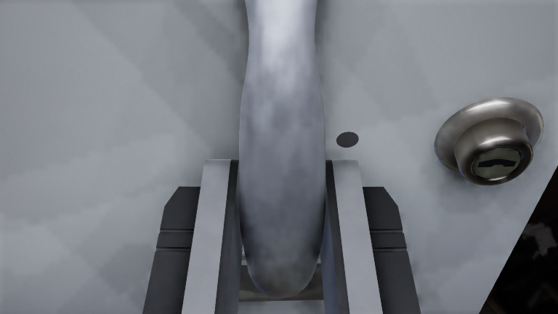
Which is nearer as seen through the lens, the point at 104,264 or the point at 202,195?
the point at 202,195

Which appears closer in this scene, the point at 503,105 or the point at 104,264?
the point at 503,105

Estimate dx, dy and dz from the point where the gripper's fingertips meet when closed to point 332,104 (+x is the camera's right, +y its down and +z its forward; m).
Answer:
(0.011, -0.023, 0.005)

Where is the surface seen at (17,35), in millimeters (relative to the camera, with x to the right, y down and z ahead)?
(-48, -22, 104)

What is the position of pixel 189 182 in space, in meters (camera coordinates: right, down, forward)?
(-0.022, 0.006, 0.136)

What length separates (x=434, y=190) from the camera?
0.141 metres

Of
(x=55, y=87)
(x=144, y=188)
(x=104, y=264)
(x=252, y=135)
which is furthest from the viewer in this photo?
(x=104, y=264)

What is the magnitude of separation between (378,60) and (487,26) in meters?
0.021

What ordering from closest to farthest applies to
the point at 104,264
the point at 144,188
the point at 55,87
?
the point at 55,87 → the point at 144,188 → the point at 104,264

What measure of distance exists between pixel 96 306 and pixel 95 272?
0.020m

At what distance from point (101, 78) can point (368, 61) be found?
0.053 meters

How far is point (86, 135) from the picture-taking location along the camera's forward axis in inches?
4.87

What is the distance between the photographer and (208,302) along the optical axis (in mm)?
87

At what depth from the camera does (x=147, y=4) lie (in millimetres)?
100

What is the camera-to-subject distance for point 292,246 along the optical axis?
0.108m

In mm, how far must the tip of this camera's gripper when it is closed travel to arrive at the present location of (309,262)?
12

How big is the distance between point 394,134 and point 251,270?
4.3cm

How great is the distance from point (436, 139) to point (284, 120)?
50mm

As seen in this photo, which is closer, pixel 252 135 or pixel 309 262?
pixel 252 135

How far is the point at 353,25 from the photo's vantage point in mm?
105

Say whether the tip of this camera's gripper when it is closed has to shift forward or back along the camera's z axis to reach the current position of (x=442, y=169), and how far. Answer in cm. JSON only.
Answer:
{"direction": "forward", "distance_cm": 2.1}

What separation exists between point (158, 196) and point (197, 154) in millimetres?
19

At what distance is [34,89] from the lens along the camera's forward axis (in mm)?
114

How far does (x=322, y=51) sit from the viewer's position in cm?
10.9

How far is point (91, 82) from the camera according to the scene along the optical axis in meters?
0.113

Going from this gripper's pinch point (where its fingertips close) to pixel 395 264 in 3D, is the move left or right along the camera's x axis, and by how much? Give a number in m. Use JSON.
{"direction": "right", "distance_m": 0.020}

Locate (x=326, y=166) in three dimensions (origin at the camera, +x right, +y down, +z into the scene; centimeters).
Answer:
(0.9, 0.2, 10.8)
